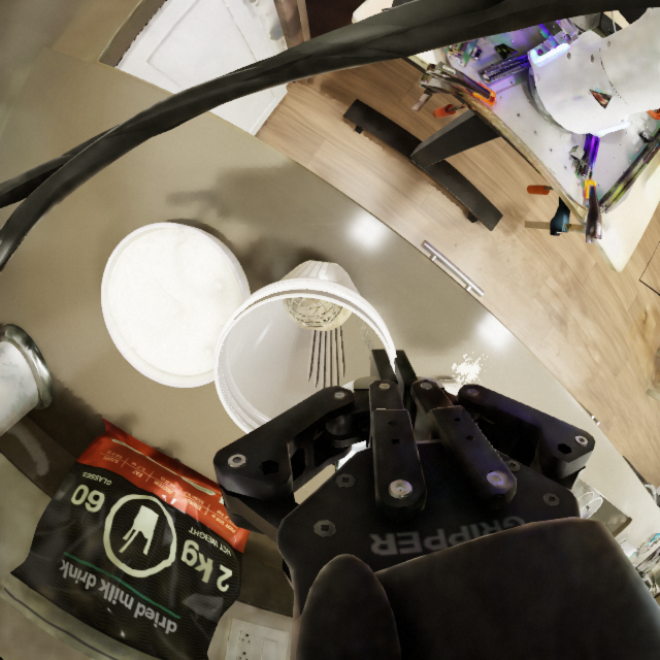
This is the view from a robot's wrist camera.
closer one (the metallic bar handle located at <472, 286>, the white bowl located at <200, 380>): white bowl
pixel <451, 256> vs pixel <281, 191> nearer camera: pixel <281, 191>
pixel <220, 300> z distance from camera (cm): 28.8
